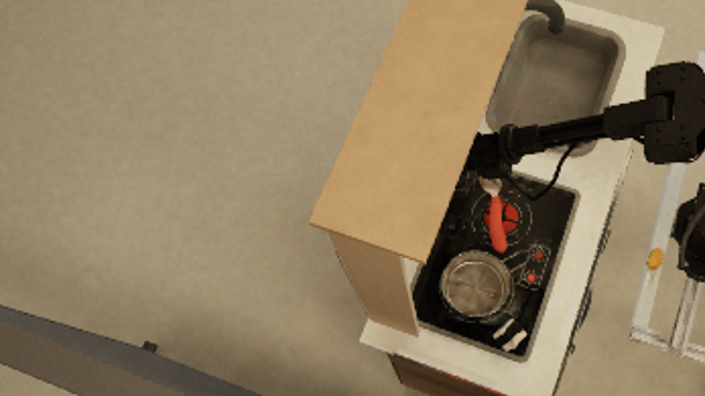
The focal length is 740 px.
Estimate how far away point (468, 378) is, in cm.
103.8
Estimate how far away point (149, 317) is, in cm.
180.2
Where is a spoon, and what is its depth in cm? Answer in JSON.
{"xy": [494, 210], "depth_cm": 110.3}
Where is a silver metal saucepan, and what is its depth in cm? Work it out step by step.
Pixel: (472, 273)
Edges: (462, 253), (509, 287)
Apparent span = √((509 - 462)² + (287 - 253)²) = 58 px
Physical span ≈ 8.3 cm
Distance from the camera = focal length · physical span / apparent span = 740 · 8.3 / 58 = 105.9 cm
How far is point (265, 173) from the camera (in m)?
1.923
